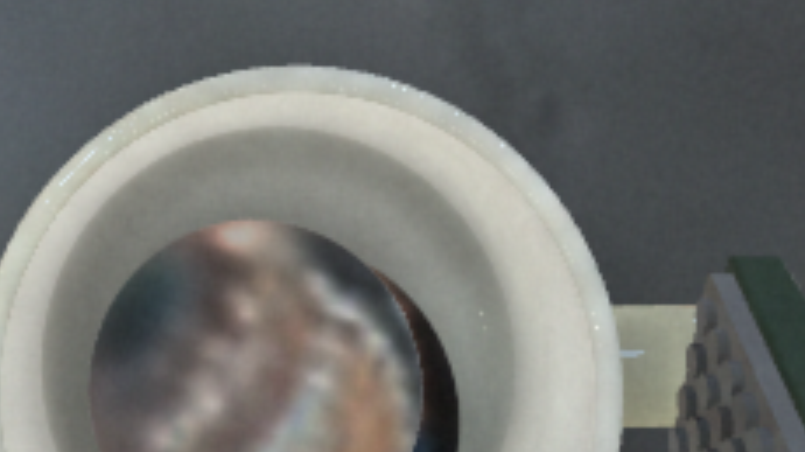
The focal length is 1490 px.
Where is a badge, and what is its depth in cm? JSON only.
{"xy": [288, 355], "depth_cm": 24.9}
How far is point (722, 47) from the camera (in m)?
0.277
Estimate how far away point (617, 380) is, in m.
0.180
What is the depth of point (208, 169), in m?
0.269
